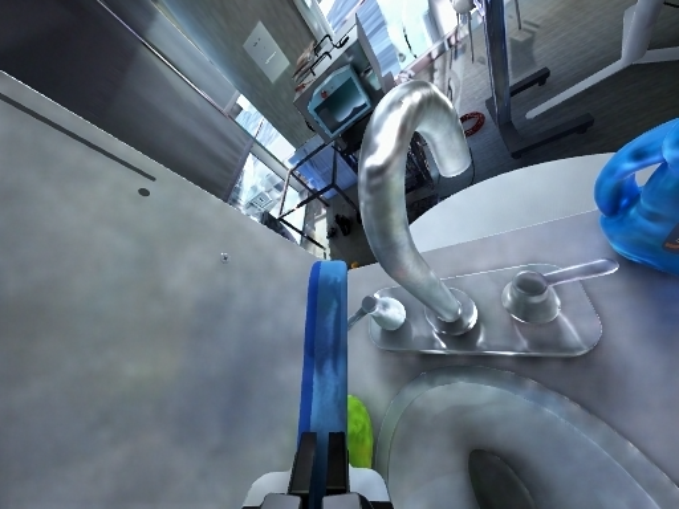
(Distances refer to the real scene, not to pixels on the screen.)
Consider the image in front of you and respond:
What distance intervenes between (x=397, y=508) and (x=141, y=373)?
202 millimetres

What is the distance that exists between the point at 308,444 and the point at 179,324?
0.10 metres

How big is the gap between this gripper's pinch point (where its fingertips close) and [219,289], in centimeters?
11.0

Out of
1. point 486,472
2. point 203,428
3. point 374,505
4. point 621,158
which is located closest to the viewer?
point 374,505

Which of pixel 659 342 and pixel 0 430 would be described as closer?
pixel 0 430

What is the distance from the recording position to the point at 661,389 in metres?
0.11

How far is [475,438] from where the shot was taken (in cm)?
18.2

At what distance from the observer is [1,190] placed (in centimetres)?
8.9

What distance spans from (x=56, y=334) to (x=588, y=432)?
0.27 m

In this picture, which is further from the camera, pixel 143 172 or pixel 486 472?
pixel 486 472

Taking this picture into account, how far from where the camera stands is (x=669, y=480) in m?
0.10

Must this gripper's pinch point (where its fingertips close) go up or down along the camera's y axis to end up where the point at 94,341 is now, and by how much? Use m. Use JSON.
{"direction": "up", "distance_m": 0.040}

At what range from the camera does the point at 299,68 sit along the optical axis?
131.0 cm

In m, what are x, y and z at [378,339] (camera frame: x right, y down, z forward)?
(0.037, 0.082, 0.197)

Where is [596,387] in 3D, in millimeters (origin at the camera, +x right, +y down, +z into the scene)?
(150, 78, 121)

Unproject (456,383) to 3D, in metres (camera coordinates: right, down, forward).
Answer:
(0.091, 0.101, 0.161)

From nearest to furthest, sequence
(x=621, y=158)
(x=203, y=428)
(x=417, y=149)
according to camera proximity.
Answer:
(x=621, y=158) < (x=203, y=428) < (x=417, y=149)

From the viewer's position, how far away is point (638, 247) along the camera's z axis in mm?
117

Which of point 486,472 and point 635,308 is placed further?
point 486,472

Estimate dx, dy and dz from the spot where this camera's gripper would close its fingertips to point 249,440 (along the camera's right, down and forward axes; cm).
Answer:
(-5.4, 4.5, 4.4)

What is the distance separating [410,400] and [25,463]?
207mm

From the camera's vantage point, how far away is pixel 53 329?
0.09 m

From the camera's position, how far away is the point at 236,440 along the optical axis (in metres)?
0.14

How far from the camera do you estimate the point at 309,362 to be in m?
0.09

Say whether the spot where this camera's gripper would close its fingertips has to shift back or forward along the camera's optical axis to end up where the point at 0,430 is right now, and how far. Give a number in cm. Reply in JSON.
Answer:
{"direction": "back", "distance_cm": 2.0}

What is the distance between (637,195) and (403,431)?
0.739ft

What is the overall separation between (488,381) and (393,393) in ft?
0.25
